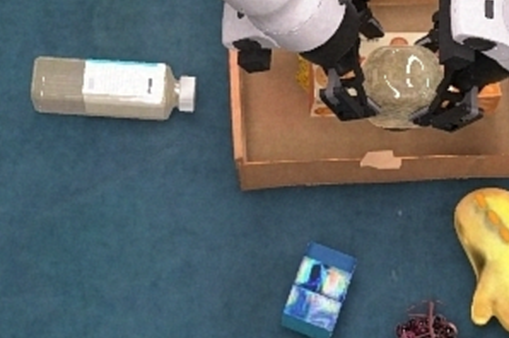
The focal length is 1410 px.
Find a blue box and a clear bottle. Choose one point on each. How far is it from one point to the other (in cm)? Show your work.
Blue box: pixel (321, 291), depth ~ 164.6 cm
Clear bottle: pixel (58, 86), depth ~ 172.3 cm
Gap across the image ~ 40.2 cm
Depth gap = 172.3 - 164.6 = 7.7 cm
Total distance = sqrt(gap across the image**2 + depth gap**2) = sqrt(40.2**2 + 7.7**2) = 40.9 cm
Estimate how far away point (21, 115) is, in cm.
176.7
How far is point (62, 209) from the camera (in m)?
1.729
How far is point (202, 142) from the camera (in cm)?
176.5
